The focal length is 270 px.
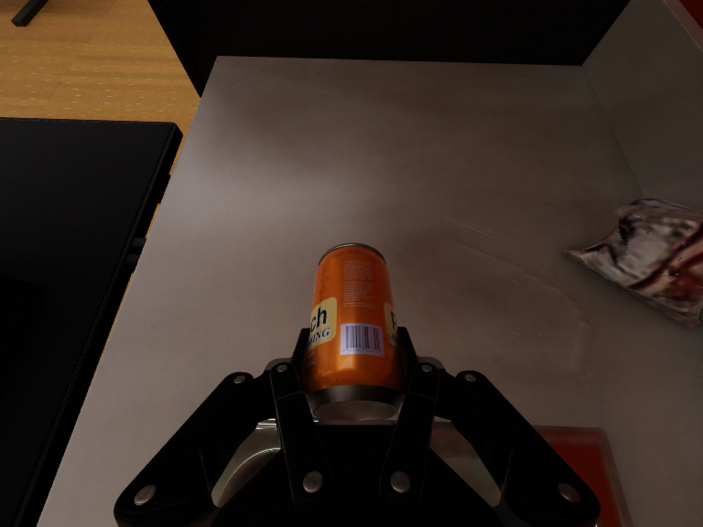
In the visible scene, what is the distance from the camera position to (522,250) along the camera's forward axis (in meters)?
0.308

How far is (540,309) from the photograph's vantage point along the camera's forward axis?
281 millimetres

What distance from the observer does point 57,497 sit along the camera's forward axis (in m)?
0.219

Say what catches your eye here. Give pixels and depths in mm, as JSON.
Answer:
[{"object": "orange can", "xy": [372, 368], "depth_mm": 130}]

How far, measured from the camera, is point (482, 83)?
41.9 centimetres

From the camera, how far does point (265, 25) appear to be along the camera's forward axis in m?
0.404

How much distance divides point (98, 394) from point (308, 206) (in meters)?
0.276

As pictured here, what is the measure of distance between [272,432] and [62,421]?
0.245 meters

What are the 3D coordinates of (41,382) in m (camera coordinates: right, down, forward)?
(-0.343, 0.132, 0.297)

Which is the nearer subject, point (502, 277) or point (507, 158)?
point (502, 277)

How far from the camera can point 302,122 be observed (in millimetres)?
385

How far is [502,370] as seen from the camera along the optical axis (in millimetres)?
258

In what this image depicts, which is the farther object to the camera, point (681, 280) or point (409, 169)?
point (409, 169)

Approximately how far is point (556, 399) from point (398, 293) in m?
0.173

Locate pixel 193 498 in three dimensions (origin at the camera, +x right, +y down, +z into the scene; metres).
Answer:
(-0.046, 0.068, 0.078)

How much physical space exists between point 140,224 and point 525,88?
2.004ft

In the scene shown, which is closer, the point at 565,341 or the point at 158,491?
the point at 158,491

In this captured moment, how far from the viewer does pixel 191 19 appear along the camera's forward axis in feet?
1.314
